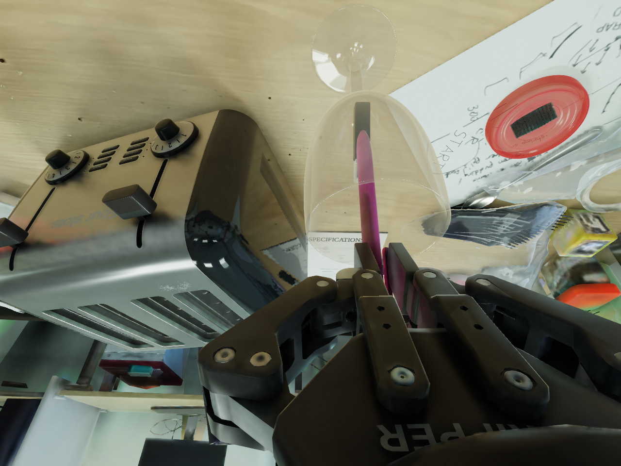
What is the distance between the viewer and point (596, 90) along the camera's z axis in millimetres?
319

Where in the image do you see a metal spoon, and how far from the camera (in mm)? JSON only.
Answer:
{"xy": [583, 140], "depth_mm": 361}

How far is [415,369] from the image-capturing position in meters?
0.07

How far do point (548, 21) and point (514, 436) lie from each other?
0.36 m

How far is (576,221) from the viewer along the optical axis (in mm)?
450

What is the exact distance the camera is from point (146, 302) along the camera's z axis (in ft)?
1.07

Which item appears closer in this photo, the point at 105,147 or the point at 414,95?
the point at 414,95

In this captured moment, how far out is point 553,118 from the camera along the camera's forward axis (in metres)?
0.33

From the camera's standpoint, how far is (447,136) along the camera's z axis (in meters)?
0.36

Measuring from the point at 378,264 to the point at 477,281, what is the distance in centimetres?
5.5

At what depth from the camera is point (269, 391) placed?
0.08 metres

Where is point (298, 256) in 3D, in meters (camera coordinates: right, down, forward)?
(-0.016, 0.030, 0.406)

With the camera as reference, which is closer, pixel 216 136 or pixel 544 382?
pixel 544 382

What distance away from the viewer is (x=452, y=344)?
0.295 ft

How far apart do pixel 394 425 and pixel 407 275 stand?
0.244ft

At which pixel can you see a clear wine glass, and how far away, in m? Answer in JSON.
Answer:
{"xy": [367, 121], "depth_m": 0.166}

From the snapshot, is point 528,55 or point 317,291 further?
point 528,55

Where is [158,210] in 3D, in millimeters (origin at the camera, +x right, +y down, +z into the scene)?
(-126, -19, 259)

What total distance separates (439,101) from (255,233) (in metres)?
0.24
